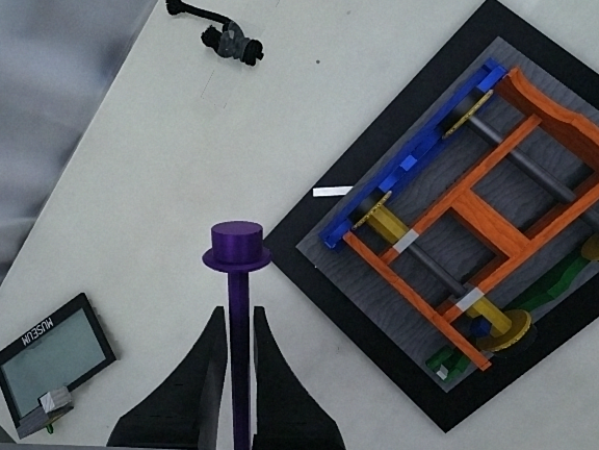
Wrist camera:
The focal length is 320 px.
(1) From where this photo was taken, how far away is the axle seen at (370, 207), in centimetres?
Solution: That's 25.8 cm.
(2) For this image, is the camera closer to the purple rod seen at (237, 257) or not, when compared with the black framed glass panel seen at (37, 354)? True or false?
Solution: true
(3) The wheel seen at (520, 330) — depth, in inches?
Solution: Looks like 9.7 in.
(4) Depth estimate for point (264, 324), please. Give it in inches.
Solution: It's about 4.8 in away.
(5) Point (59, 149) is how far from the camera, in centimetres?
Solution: Estimated at 34.3 cm.
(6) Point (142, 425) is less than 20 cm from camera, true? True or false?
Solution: true
